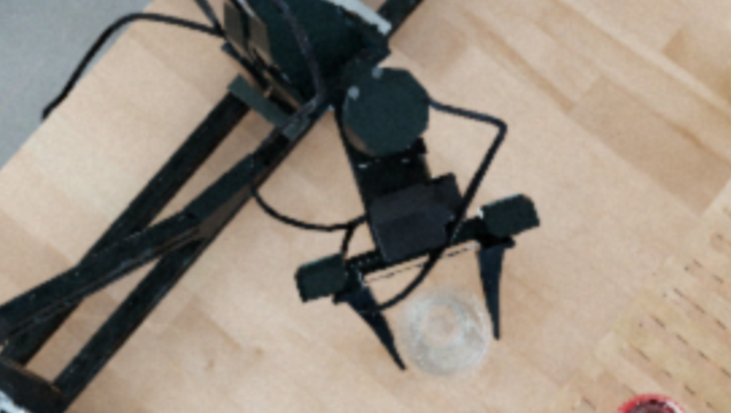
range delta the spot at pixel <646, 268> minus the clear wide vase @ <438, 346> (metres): 0.19
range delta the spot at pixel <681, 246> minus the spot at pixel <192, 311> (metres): -0.21
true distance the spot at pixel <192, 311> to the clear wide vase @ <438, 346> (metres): 0.31
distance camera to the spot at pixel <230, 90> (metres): 1.37
